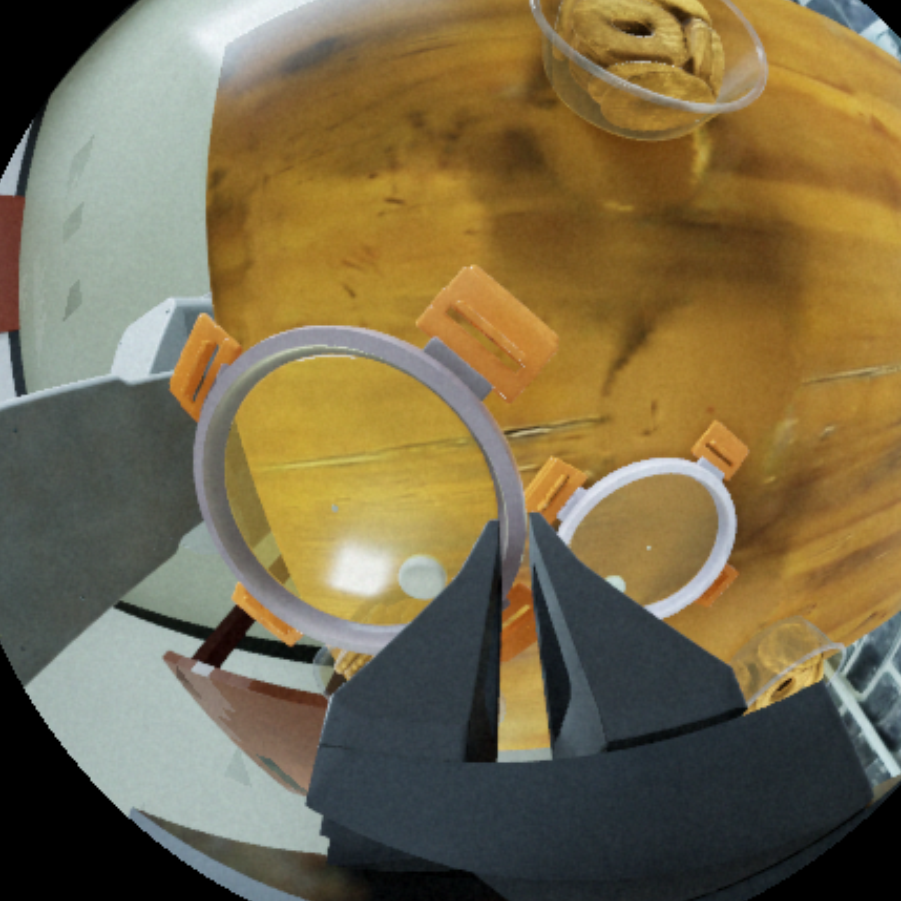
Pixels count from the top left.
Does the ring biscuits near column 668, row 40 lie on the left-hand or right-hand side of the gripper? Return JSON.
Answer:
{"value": "right"}
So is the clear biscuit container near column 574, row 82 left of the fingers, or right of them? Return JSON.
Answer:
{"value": "right"}
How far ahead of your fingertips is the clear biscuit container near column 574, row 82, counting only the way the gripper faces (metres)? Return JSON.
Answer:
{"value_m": 0.095}
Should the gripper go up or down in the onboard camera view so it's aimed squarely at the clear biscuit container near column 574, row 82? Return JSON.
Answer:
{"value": "up"}
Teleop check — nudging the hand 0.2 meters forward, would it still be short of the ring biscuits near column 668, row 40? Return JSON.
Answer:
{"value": false}
